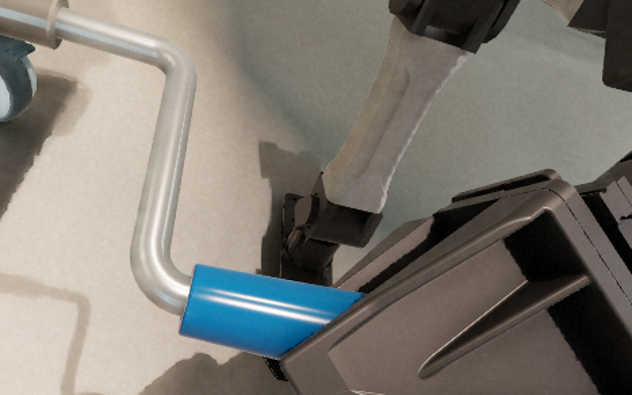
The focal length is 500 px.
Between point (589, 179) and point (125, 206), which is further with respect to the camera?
point (589, 179)

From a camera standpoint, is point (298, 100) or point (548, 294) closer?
point (548, 294)

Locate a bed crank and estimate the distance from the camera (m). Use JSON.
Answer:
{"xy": [274, 329], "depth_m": 0.132}

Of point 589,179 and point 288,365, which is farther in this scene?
point 589,179

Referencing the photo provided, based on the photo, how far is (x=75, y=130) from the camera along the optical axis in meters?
0.68

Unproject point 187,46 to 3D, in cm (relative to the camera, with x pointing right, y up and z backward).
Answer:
(-24.3, 28.5, -91.1)

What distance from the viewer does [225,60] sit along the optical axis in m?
0.93

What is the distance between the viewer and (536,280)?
143 mm

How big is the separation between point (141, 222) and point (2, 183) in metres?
0.56

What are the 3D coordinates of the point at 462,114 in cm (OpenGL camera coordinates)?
(32.2, 18.6, -112.7)

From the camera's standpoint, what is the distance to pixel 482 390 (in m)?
0.14

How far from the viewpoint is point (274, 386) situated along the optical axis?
1.825 ft

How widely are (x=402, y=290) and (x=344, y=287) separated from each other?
37mm

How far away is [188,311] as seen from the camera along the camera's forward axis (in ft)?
0.42

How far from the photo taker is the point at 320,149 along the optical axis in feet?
2.82

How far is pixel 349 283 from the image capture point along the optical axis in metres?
0.17

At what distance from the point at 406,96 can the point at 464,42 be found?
67 mm

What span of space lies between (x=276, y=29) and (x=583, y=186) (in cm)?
101.5
